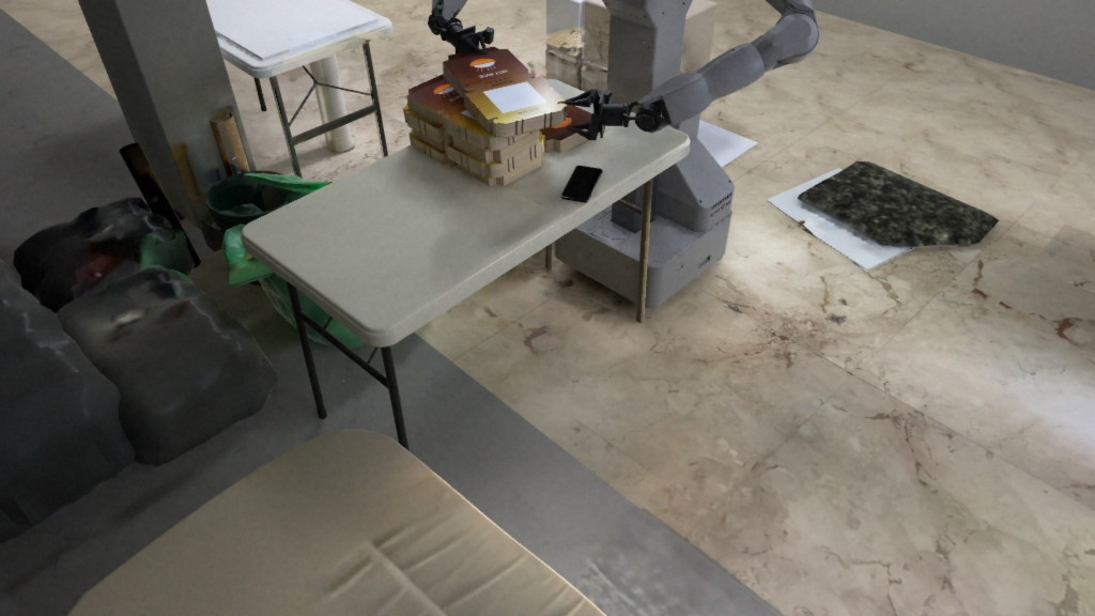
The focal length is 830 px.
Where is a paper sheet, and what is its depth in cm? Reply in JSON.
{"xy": [874, 251], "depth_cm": 328.4}
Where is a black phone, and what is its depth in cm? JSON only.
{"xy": [583, 179], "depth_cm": 231.3}
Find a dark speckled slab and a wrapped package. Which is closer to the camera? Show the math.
Dark speckled slab: at (850, 203), depth ~ 346.5 cm
Wrapped package: at (561, 34), depth ~ 392.5 cm
Depths: 346.5 < 392.5
Closer to the camera: dark speckled slab
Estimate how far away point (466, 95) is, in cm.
223.6
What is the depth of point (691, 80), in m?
2.120
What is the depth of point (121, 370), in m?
2.409
